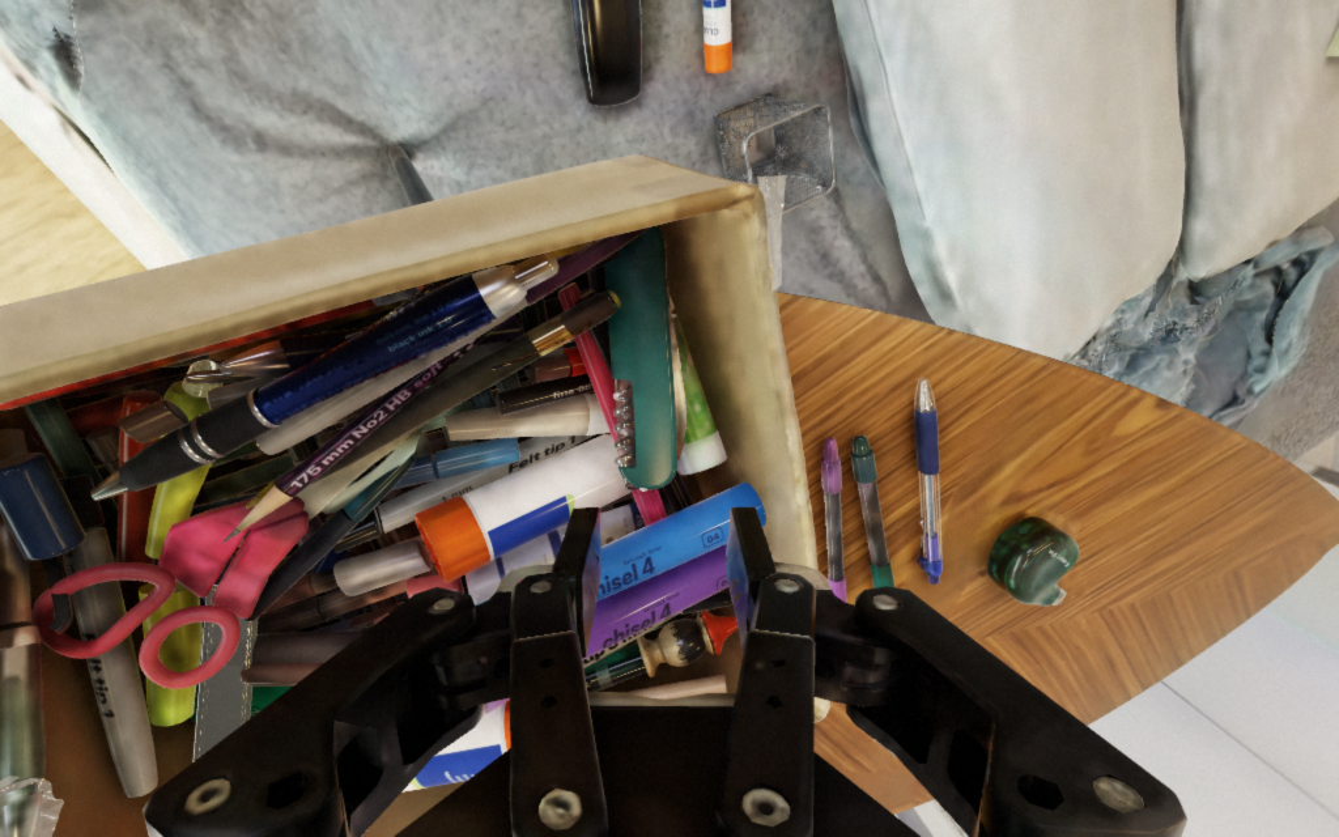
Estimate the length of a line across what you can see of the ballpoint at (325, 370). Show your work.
Actual size ≈ 13.9 cm
Edge pixels: (95, 486), (554, 257)
Apparent size = √((554 − 95)² + (486 − 257)²) = 513 px
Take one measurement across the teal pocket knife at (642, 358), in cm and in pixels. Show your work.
Actual size ≈ 2.3 cm
Edge pixels: (610, 360), (679, 356)
Apparent size = √((679 − 610)² + (360 − 356)²) = 69 px
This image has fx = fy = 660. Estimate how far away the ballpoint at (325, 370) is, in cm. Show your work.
Depth = focal length × actual size ÷ apparent size = 660 × 13.9 ÷ 513 = 17.9 cm
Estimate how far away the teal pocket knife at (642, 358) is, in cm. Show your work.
Depth = focal length × actual size ÷ apparent size = 660 × 2.3 ÷ 69 = 22.0 cm
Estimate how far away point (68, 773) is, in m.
0.194
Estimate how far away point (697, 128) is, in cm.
72.6
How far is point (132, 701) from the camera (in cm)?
21.0
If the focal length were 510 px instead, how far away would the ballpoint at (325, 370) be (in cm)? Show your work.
Depth = focal length × actual size ÷ apparent size = 510 × 13.9 ÷ 513 = 13.8 cm
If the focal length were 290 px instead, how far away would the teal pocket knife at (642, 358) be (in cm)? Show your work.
Depth = focal length × actual size ÷ apparent size = 290 × 2.3 ÷ 69 = 9.7 cm
